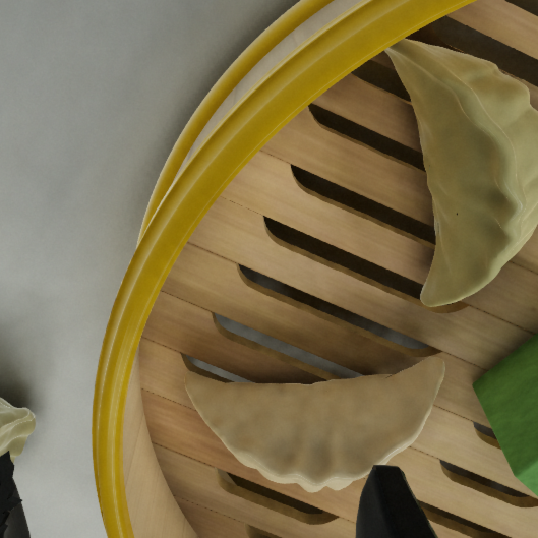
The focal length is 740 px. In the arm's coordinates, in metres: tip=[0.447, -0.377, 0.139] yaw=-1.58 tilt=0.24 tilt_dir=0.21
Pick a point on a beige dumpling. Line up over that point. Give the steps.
Beige dumpling: pixel (272, 428)
Going straight down, the gripper lands at: (217, 304)
Error right in the picture ≈ 0.013 m
Error up in the picture ≈ -0.021 m
Picture right, in the arm's axes = (cos(yaw), sin(yaw)) = (cos(-1.58), sin(-1.58)) = (-0.009, -1.000)
Picture up, in the arm's axes = (-sin(yaw), cos(yaw)) = (1.000, -0.009)
Move = error right · picture right + error up · picture up = 0.013 · (-0.009, -1.000) + (-0.021) · (1.000, -0.009) = (-0.021, -0.013) m
Goal = tip + move = (0.447, -0.377) + (-0.021, -0.013) = (0.426, -0.390) m
Length of the move = √((-0.021)² + (-0.013)²) = 0.025 m
Lined up before the move (within 0.02 m)? 0.025 ≥ 0.02, so no
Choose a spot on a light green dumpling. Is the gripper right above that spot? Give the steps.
Light green dumpling: pixel (484, 119)
Going straight down, the gripper lands at: (217, 304)
Error right in the picture ≈ 0.049 m
Error up in the picture ≈ 0.053 m
Picture right, in the arm's axes = (cos(yaw), sin(yaw)) = (cos(-1.58), sin(-1.58)) = (-0.009, -1.000)
Picture up, in the arm's axes = (-sin(yaw), cos(yaw)) = (1.000, -0.009)
Move = error right · picture right + error up · picture up = 0.049 · (-0.009, -1.000) + 0.053 · (1.000, -0.009) = (0.053, -0.049) m
Goal = tip + move = (0.447, -0.377) + (0.053, -0.049) = (0.500, -0.426) m
Length of the move = √(0.053² + (-0.049)²) = 0.072 m
Lined up (within 0.02 m)? 0.072 ≥ 0.02, so no
